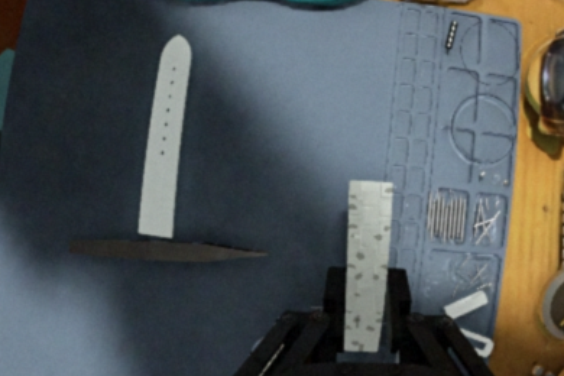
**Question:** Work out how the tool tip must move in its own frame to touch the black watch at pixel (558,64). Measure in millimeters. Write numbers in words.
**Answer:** Ninety-one millimetres to the right, then seventy-seven millimetres up, then sixty-three millimetres forward.

